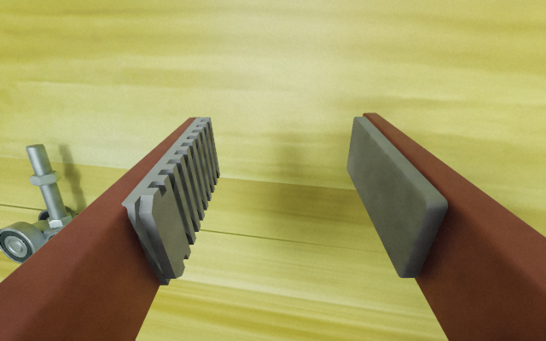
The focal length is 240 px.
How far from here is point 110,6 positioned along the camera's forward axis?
165 mm

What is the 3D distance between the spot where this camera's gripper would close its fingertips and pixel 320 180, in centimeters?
11.1

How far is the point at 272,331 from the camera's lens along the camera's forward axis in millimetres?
236

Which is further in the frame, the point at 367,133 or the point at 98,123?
the point at 98,123

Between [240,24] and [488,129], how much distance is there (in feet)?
0.563

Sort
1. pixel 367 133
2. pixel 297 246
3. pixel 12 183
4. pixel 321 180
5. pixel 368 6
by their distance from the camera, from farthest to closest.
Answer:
pixel 12 183
pixel 297 246
pixel 321 180
pixel 368 6
pixel 367 133

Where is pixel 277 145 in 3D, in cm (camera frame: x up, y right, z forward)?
(1.8, 0.3, 17.7)

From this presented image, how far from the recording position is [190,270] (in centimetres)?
22.8

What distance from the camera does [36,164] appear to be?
18.3 cm

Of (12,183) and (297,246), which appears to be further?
(12,183)

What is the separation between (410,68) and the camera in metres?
0.149

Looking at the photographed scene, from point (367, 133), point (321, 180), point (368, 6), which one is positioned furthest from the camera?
point (321, 180)

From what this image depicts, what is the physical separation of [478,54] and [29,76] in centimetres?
31.6

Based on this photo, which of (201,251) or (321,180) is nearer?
(321,180)

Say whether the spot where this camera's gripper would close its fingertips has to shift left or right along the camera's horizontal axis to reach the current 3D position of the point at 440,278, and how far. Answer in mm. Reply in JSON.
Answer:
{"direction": "right", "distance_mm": 23}

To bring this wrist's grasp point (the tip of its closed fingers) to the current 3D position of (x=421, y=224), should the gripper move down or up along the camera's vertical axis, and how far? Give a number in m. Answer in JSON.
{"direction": "down", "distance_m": 0.016}

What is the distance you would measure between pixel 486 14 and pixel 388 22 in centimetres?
5.2

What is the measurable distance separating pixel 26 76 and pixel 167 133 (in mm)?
121

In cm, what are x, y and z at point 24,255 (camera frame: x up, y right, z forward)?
(-6.8, -20.0, 19.4)

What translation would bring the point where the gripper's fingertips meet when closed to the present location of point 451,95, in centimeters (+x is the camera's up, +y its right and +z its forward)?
(3.9, 10.8, 7.4)

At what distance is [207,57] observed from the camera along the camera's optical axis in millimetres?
165

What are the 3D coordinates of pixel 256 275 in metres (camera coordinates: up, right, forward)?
(-0.095, -0.015, 0.218)

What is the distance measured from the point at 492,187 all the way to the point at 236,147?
0.588 ft

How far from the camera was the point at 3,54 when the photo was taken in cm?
18.8

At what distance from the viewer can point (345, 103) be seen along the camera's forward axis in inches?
6.34

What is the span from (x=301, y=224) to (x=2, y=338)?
182 mm

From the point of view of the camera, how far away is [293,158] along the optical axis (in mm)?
178
